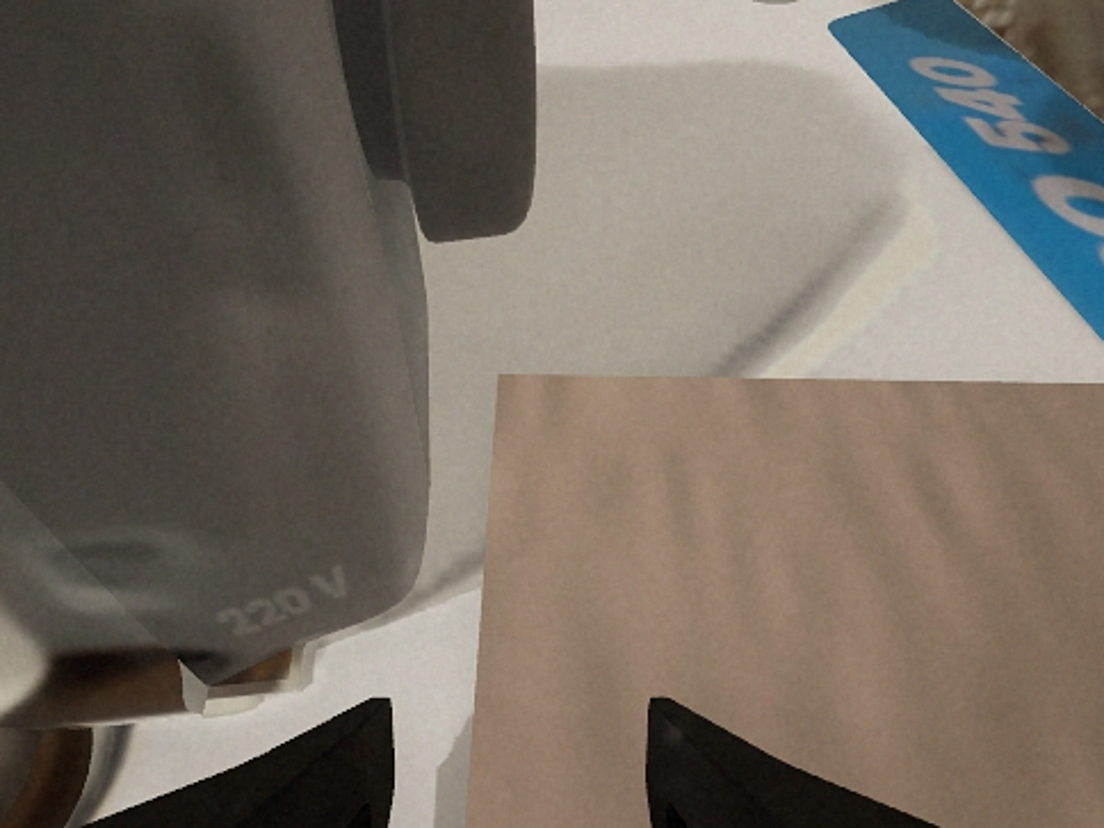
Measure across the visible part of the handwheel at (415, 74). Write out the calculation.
Actual span ≈ 2.8 cm
Edge pixels: (344, 80), (535, 65)
Span in the image = √((535 - 344)² + (80 - 65)²) = 192 px
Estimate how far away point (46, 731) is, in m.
0.112
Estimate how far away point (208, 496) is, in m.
0.083
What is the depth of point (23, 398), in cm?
6.7
